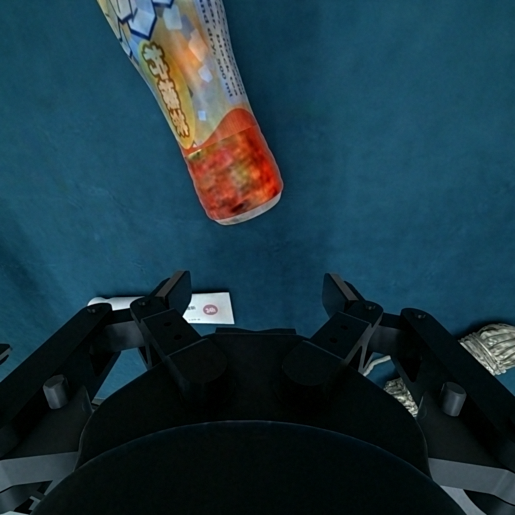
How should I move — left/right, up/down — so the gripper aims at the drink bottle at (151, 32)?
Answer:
Left 53 mm and up 136 mm
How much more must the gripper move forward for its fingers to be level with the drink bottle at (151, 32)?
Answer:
6 mm
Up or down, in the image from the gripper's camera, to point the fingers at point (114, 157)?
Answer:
Up
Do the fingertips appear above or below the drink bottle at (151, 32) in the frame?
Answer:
Below
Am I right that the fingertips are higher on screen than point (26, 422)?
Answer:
Yes
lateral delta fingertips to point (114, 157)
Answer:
Left 135 mm
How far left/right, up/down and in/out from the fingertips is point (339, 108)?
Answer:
Right 62 mm, up 116 mm and forward 62 mm
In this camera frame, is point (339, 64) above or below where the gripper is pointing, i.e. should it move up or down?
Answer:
Up
